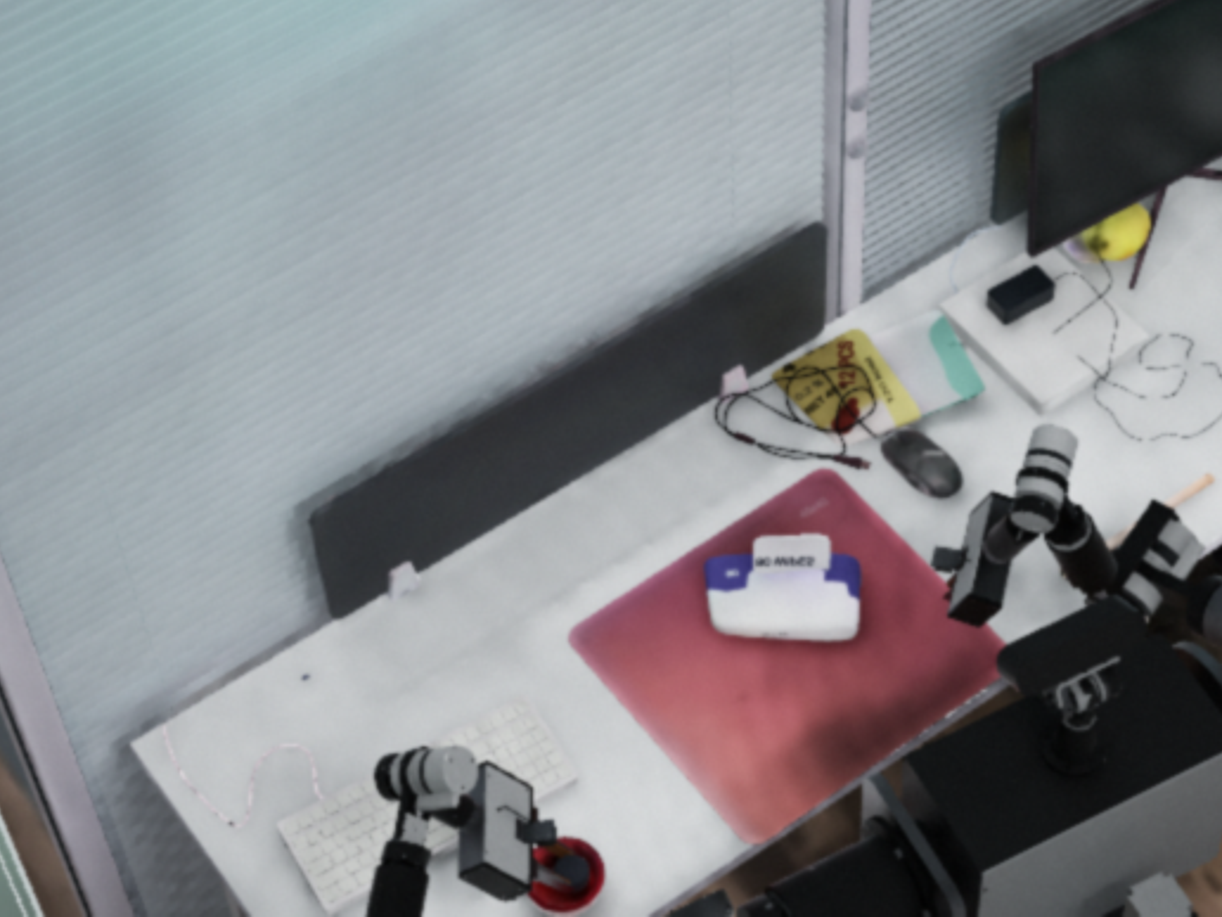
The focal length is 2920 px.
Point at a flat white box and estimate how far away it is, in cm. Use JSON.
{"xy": [1040, 373], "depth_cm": 401.8}
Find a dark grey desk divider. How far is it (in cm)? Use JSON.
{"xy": [593, 411], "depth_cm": 385.5}
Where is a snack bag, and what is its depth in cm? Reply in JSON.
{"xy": [879, 420], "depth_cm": 399.0}
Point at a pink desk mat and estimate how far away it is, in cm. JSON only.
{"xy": [799, 702], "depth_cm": 373.5}
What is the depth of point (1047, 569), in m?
3.854
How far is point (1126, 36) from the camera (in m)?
3.834
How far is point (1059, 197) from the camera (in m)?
3.991
